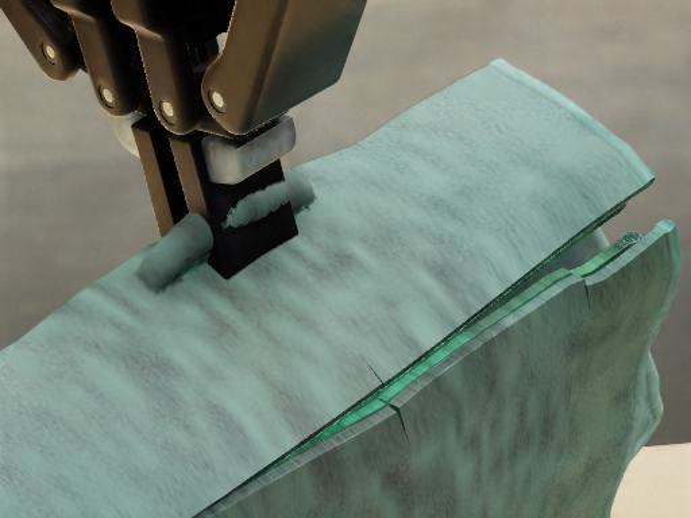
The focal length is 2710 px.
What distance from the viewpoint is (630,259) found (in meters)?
0.607

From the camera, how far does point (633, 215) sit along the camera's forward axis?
3.398 ft

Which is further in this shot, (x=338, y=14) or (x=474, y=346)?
(x=474, y=346)

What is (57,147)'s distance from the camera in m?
0.960

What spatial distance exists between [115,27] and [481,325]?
0.103 meters

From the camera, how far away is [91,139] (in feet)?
3.152

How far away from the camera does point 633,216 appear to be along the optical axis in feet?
3.400

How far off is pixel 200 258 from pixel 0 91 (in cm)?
38.1

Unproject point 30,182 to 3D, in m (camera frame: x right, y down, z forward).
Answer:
(-0.113, -0.027, 0.969)

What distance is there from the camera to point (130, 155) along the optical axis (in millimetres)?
969

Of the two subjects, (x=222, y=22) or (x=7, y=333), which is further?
(x=7, y=333)

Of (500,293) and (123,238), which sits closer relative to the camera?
(500,293)

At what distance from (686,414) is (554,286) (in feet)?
1.762

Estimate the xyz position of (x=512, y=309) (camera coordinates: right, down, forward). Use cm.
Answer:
(3.6, 1.1, 59.1)

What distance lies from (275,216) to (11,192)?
1.332ft

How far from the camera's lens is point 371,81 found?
96.6 centimetres

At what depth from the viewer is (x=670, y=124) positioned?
100.7 cm

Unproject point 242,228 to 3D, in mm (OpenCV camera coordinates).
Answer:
(-22, -6, 573)

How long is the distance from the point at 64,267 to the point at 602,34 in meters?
0.215

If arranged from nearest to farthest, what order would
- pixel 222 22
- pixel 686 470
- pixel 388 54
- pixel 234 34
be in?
1. pixel 234 34
2. pixel 222 22
3. pixel 686 470
4. pixel 388 54

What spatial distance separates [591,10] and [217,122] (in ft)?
1.411

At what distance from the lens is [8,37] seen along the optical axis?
92.2 cm

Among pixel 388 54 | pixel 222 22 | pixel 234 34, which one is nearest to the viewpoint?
pixel 234 34
